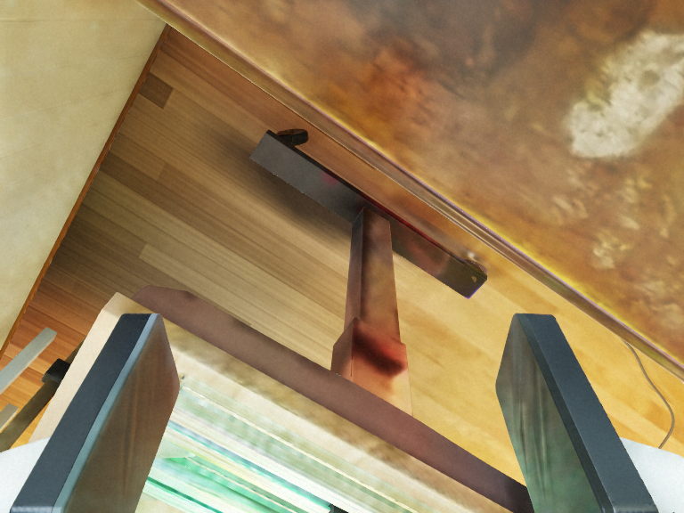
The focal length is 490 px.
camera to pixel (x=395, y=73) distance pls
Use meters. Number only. 0.278
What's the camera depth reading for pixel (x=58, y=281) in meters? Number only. 1.381
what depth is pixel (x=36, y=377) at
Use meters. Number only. 1.550
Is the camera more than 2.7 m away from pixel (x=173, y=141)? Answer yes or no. No.
